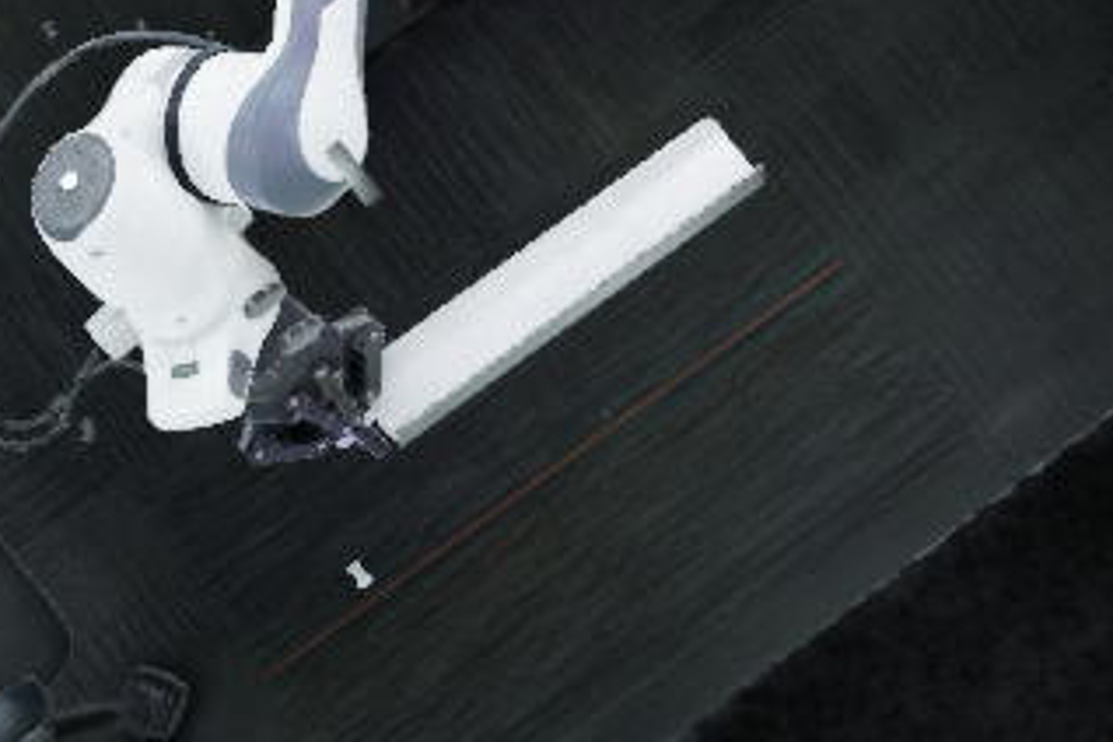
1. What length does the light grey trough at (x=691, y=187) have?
about 0.3 m
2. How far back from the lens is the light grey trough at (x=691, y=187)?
about 4.5 m
